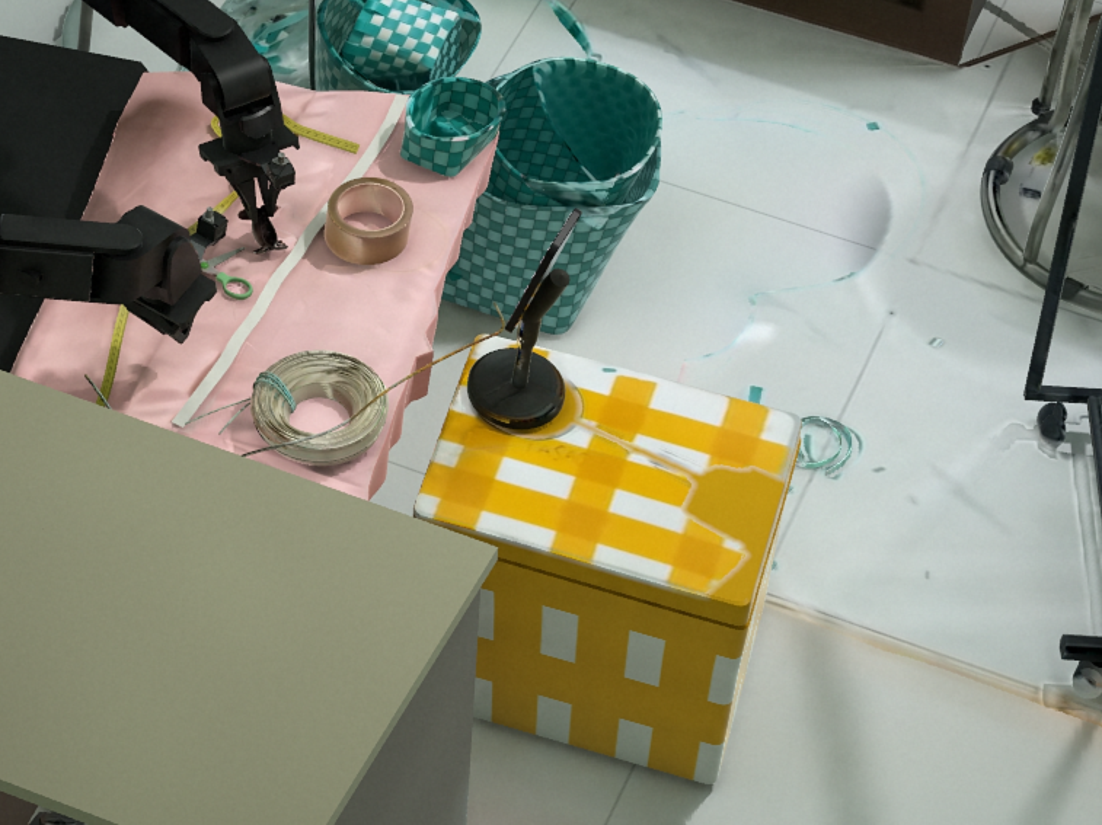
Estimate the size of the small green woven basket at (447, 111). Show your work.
True size ~ 11.3 cm
Edges: (406, 108), (493, 139)
Size in pixels = sqrt((493 - 406)**2 + (139 - 108)**2) = 92 px
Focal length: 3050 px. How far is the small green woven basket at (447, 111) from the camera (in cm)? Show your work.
Depth = focal length * true size / size in pixels = 3050 * 11.3 / 92 = 374.6 cm
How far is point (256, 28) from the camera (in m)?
4.166
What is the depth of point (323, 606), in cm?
266.6
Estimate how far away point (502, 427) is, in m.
3.329
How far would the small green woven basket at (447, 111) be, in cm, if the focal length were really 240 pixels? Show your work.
Depth = focal length * true size / size in pixels = 240 * 11.3 / 92 = 29.5 cm
